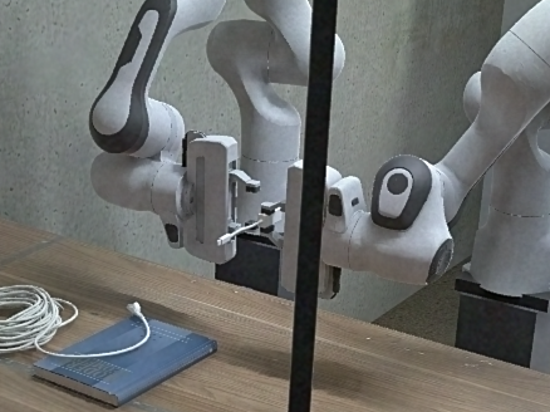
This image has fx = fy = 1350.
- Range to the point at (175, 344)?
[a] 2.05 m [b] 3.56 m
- a
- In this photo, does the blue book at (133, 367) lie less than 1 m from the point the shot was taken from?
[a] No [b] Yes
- a
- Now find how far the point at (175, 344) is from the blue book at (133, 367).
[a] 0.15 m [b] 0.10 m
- b
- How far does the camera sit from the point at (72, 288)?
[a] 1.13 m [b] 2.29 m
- b
